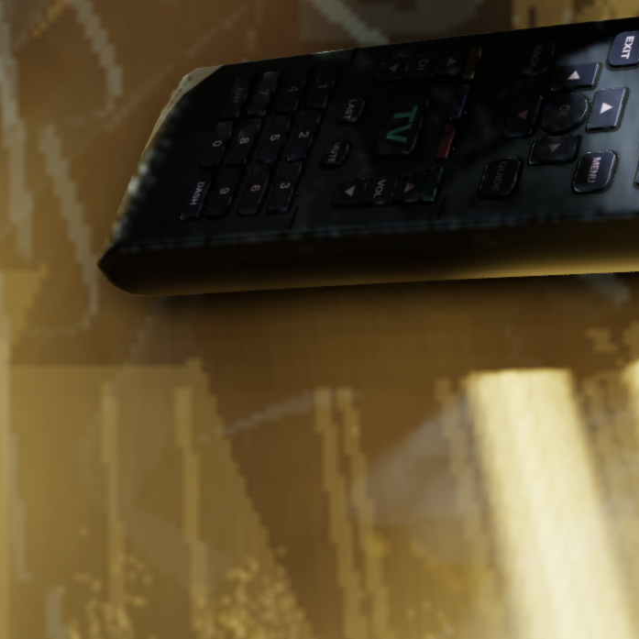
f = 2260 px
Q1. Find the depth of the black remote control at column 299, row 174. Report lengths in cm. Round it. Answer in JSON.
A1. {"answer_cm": 48}

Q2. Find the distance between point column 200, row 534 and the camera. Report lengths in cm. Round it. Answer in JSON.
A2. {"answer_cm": 46}

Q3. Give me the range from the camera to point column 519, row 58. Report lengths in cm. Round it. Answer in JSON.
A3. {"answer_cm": 47}

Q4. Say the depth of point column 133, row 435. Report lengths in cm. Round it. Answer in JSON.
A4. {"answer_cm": 49}

